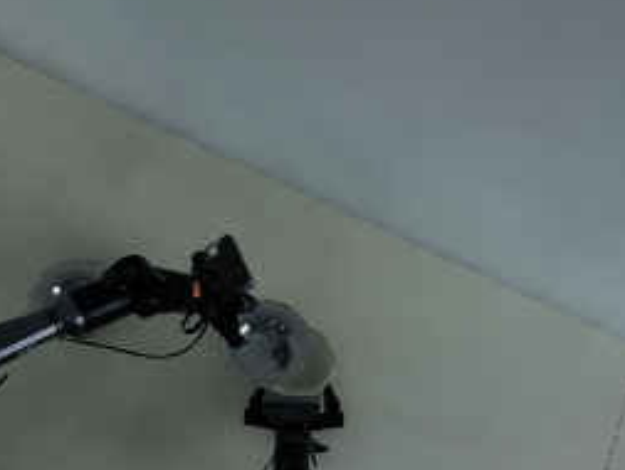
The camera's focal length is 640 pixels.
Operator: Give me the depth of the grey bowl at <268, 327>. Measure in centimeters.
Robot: Roughly 108 cm.
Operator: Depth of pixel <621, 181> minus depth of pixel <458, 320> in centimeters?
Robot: Roughly -35 cm.
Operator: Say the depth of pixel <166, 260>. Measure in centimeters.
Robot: Roughly 122 cm.
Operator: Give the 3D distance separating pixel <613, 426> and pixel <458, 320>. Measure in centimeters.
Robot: Roughly 35 cm.
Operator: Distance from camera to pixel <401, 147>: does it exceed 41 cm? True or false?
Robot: True.
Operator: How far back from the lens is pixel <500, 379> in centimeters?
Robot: Roughly 114 cm.
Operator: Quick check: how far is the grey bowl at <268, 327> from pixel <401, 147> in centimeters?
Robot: Roughly 37 cm.
